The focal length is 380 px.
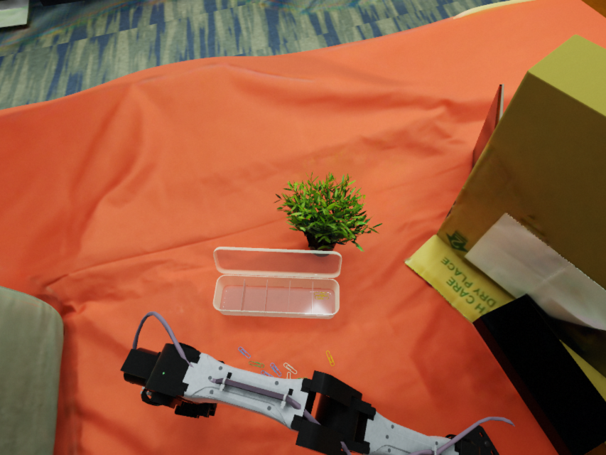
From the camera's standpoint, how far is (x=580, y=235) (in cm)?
65.1

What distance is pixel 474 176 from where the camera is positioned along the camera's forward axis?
764 millimetres

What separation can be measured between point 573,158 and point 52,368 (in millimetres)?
1028

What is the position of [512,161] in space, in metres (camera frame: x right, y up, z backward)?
(0.380, 0.119, -0.671)

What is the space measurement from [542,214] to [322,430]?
1.803ft

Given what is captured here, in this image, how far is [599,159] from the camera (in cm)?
54.9

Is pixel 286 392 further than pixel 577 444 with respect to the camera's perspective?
No

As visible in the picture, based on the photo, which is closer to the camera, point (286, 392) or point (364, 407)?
point (286, 392)

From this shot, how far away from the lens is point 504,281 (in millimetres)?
889

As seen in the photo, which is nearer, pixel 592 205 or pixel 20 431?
pixel 592 205

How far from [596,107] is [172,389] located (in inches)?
27.92

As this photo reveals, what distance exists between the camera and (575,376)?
0.768m

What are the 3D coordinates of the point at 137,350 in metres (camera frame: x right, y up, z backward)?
(-0.279, -0.207, -0.645)

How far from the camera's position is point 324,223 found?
813 mm

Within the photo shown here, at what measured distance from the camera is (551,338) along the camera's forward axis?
31.77 inches

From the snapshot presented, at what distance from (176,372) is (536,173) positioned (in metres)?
0.669

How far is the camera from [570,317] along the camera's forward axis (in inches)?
31.11

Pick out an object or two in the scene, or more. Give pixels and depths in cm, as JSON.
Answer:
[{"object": "green plant", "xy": [317, 236], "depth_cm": 82.5}, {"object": "clear compartment box", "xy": [253, 296], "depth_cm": 91.7}, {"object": "black rectangular block", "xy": [565, 384], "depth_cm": 75.9}]
